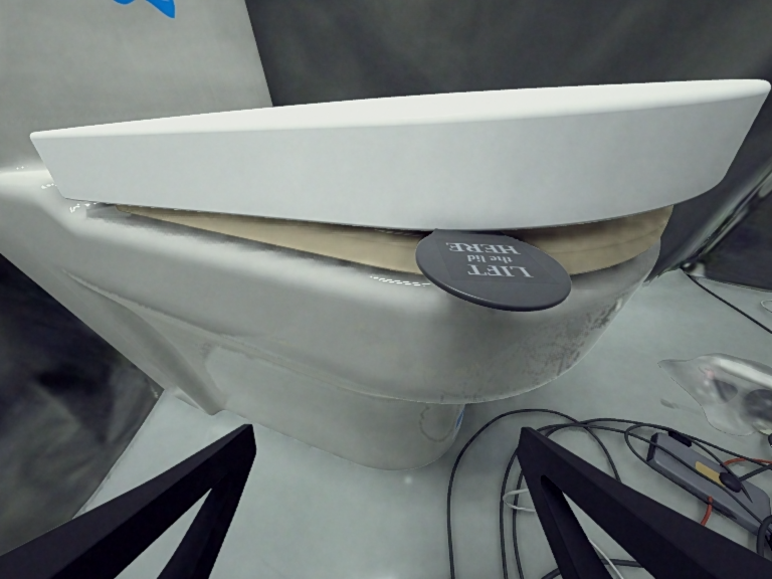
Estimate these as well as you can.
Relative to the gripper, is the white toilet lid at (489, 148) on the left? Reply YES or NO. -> NO
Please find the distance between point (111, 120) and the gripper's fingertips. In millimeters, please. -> 382
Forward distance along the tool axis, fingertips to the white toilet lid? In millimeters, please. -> 13
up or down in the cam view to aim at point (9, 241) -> up
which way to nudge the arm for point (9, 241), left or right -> left
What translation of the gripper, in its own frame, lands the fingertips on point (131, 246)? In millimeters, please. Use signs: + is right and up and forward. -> [-175, +59, +101]
